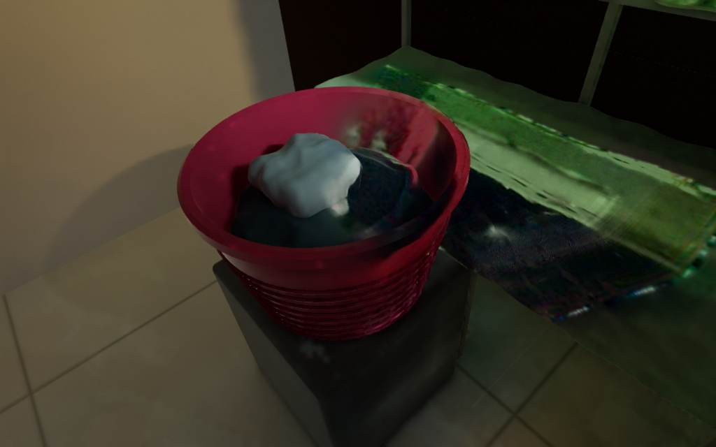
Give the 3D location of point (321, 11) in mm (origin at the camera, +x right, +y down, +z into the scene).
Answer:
(-89, -516, 1022)

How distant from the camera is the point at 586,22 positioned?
1.913ft

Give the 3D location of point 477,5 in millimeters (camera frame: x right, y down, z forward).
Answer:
(199, -362, 696)

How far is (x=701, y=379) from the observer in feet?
1.372

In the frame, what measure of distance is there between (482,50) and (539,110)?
0.611ft

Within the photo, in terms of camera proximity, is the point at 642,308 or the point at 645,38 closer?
the point at 642,308

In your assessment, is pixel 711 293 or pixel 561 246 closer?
pixel 711 293

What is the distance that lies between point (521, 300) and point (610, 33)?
14.56 inches

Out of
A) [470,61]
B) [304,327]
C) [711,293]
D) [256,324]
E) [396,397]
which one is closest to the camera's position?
[711,293]

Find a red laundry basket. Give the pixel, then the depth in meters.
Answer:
(312, 278), 0.402 meters

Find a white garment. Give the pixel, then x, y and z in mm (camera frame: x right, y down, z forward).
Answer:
[302,187], at (-60, -39, 457)

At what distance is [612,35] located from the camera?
0.555 m

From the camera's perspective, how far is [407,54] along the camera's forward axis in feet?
2.592

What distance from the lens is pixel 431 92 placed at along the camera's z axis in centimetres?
67.3

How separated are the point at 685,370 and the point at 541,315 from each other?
0.517ft

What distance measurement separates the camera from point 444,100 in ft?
2.138

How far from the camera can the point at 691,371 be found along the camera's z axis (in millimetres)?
423

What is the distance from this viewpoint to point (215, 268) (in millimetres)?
647

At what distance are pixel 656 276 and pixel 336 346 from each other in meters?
0.355
